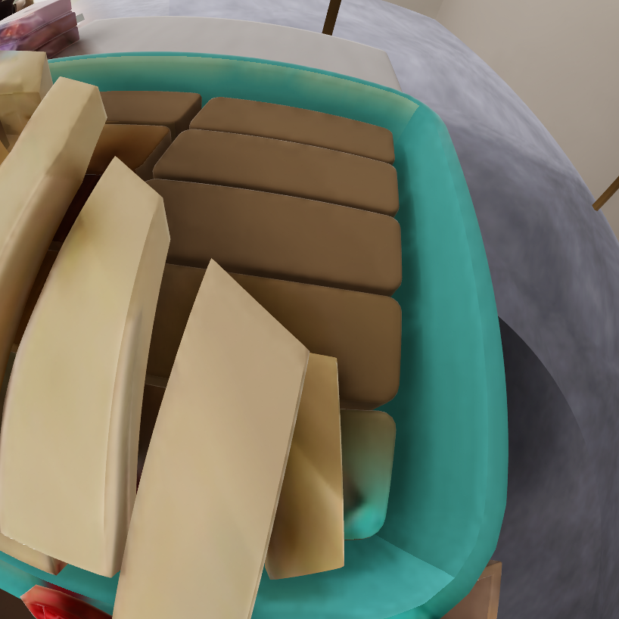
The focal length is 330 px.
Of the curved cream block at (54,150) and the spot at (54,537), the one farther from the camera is the curved cream block at (54,150).
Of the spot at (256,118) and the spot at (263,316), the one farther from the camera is the spot at (256,118).
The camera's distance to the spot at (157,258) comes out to 9.0 centimeters.
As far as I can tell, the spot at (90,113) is 9.3 centimeters from the camera.
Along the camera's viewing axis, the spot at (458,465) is 10.7 centimeters out.
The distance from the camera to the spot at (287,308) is 13.0 centimeters.
